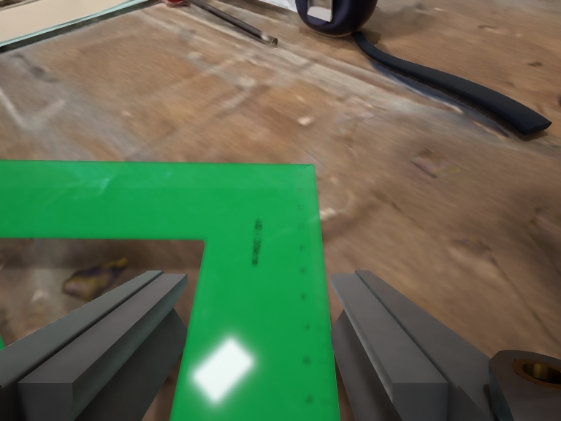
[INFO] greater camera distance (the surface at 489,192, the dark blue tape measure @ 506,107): the dark blue tape measure @ 506,107
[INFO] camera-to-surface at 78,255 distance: 137 millimetres
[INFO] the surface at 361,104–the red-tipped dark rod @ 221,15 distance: 160 millimetres
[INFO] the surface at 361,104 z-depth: 208 millimetres
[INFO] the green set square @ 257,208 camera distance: 133 millimetres
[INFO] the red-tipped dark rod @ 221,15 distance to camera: 281 millimetres
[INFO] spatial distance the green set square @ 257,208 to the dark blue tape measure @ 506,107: 164 millimetres
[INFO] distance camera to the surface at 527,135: 187 millimetres
